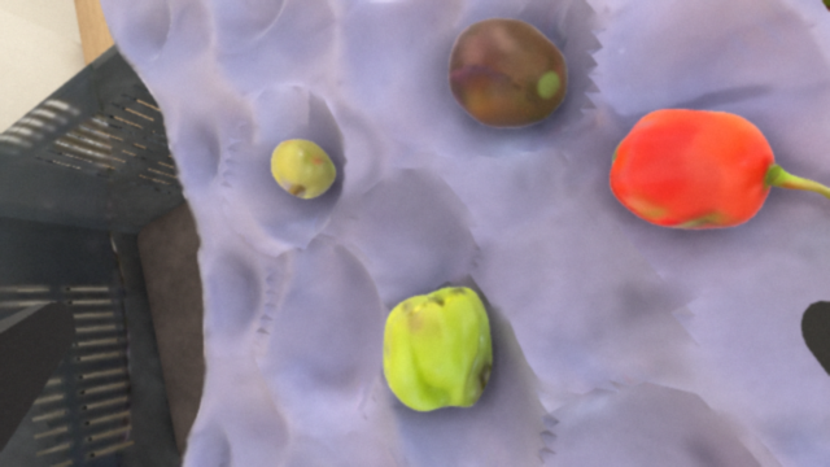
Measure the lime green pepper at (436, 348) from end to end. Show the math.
Actual size ≈ 4.6 cm
Opposite edges: (431, 293), (442, 407)
Size in pixels = √((442 − 431)² + (407 − 293)²) = 115 px
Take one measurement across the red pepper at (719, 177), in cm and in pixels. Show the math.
Actual size ≈ 3.5 cm
Opposite edges: (719, 111), (719, 227)
Size in pixels = 227 − 111 = 116 px
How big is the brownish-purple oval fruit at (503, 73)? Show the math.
Actual size ≈ 4.4 cm
Opposite edges: (448, 73), (567, 73)
Size in pixels = 567 − 448 = 119 px
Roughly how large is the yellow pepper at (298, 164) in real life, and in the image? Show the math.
Actual size ≈ 3.2 cm
Opposite edges: (278, 144), (325, 191)
Size in pixels = √((325 − 278)² + (191 − 144)²) = 66 px
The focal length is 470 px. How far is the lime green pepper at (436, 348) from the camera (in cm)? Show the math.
Distance = focal length × actual size ÷ size in pixels = 470 × 4.6 ÷ 115 = 18.8 cm
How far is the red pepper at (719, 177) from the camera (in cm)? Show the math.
Distance = focal length × actual size ÷ size in pixels = 470 × 3.5 ÷ 116 = 14.2 cm
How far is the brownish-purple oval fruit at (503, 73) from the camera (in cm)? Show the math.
Distance = focal length × actual size ÷ size in pixels = 470 × 4.4 ÷ 119 = 17.4 cm
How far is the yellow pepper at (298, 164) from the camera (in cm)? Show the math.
Distance = focal length × actual size ÷ size in pixels = 470 × 3.2 ÷ 66 = 22.8 cm
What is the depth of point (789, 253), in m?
0.146
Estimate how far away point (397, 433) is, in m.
0.188
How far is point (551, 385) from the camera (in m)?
0.164
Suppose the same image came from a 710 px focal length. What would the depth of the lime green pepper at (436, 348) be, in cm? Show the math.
Distance = focal length × actual size ÷ size in pixels = 710 × 4.6 ÷ 115 = 28.4 cm
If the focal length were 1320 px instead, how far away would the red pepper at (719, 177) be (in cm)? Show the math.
Distance = focal length × actual size ÷ size in pixels = 1320 × 3.5 ÷ 116 = 39.8 cm
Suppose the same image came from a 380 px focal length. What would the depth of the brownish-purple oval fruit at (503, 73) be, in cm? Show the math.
Distance = focal length × actual size ÷ size in pixels = 380 × 4.4 ÷ 119 = 14.1 cm
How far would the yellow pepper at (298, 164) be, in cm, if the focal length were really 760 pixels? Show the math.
Distance = focal length × actual size ÷ size in pixels = 760 × 3.2 ÷ 66 = 36.8 cm
